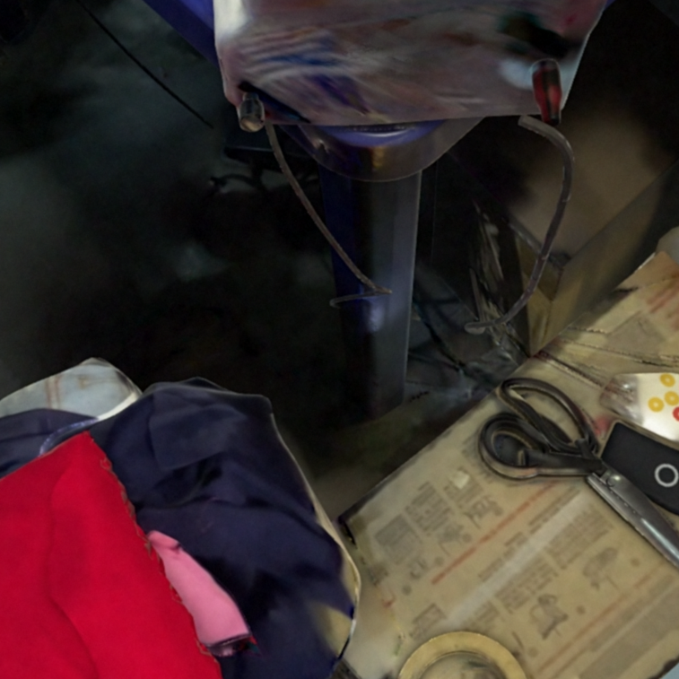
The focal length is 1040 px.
Relative to the camera, the beige tape roll at (x=430, y=650) sits at a depth of 803 millimeters.
The scene depth at the scissors at (x=650, y=523) is 840 millimeters.
As the crow flies, the beige tape roll at (x=430, y=650) to the scissors at (x=650, y=523) is 206 millimeters.
The estimated distance from the red fabric at (x=84, y=659) to pixel (x=334, y=557) is 187 millimeters.
Along the camera's viewing axis, the red fabric at (x=84, y=659) is 653 millimeters out.
